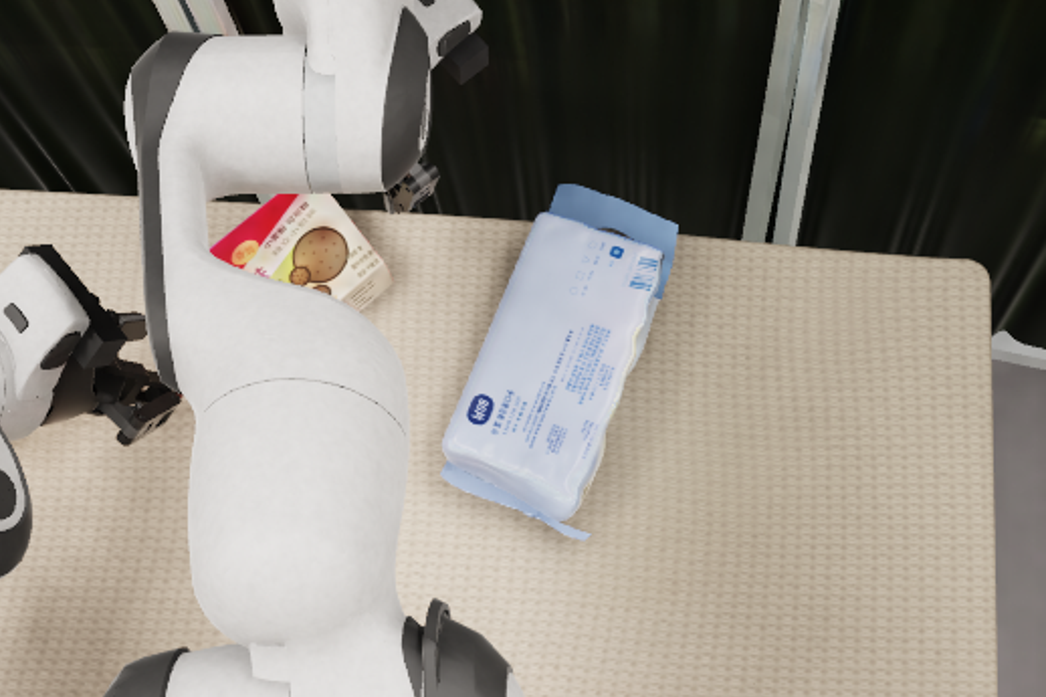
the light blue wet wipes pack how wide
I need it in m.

about 0.11 m

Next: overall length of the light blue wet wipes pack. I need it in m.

about 0.25 m

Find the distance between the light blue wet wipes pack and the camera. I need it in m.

about 1.32 m

